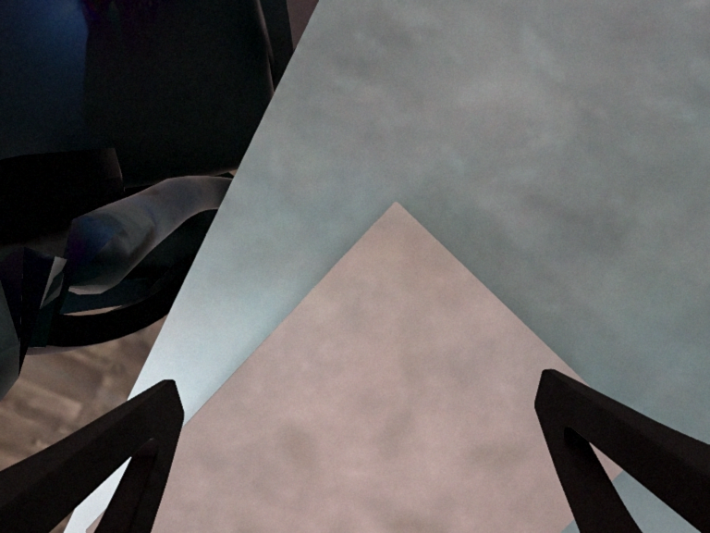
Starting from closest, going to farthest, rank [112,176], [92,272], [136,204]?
[92,272]
[136,204]
[112,176]

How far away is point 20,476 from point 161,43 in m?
0.576

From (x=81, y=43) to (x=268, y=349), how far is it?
1.790ft

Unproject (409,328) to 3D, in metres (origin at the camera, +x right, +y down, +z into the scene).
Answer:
(0.026, 0.029, 0.183)

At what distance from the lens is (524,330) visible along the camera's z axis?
0.602 ft

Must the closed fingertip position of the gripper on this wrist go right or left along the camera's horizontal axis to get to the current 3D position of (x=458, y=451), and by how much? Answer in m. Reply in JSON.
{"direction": "right", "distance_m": 0.048}

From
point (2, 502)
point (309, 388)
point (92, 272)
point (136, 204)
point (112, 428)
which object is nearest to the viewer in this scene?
point (2, 502)

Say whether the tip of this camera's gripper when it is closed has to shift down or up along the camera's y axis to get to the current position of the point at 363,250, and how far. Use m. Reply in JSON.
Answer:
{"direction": "up", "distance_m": 0.042}

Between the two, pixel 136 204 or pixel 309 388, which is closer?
pixel 309 388

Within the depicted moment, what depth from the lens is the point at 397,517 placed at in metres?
0.188

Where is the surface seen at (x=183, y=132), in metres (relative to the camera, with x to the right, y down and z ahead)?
(-0.225, -0.175, 0.508)

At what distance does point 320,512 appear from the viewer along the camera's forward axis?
0.616 ft

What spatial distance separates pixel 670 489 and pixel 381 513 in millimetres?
154

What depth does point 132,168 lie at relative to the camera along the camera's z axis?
1.697 ft

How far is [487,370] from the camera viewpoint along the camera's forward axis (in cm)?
18.5

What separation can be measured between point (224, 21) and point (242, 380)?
500 mm

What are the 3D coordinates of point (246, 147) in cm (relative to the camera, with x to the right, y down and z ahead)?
(-14.9, -16.3, 53.1)

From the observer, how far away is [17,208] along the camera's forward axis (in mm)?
236

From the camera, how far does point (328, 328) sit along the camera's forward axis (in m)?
0.183

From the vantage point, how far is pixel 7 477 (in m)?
0.062

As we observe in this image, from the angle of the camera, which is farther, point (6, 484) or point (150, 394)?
point (150, 394)

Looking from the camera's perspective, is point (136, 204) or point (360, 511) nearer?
point (360, 511)

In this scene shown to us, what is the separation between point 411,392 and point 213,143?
453 mm

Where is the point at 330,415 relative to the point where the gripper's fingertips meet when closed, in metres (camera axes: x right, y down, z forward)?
(-0.013, 0.036, 0.078)

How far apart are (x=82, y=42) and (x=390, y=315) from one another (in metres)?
0.572

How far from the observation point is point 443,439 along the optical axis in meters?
0.186

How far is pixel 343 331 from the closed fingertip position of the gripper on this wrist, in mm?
76
